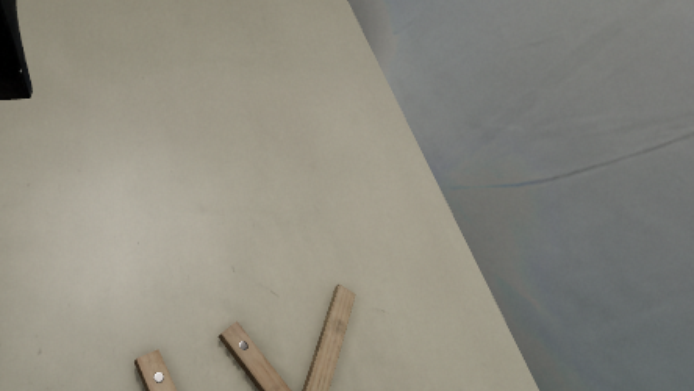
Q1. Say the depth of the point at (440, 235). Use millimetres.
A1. 577mm

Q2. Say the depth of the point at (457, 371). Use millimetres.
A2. 473mm

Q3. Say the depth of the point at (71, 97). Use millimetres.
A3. 402mm

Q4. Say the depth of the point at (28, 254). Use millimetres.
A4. 304mm

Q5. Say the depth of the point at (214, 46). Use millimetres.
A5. 563mm

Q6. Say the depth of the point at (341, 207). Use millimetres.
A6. 517mm

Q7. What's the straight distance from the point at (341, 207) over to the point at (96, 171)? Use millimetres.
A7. 247mm

